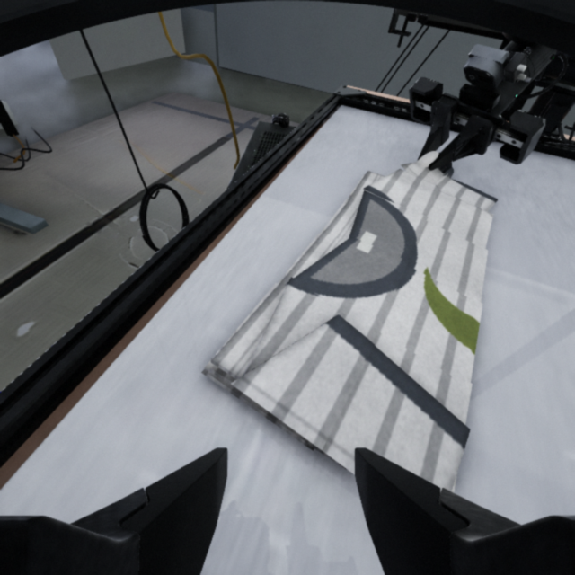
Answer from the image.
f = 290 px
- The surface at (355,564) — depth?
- 5.2in
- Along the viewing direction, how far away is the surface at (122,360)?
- 7.3in
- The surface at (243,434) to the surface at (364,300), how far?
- 4.9in
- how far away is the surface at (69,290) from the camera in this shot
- 45.1in
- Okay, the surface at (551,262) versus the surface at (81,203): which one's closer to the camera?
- the surface at (551,262)
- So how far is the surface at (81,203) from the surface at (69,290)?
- 24.9in
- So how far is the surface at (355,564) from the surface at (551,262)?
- 13.5in
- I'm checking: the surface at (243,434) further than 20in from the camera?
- no
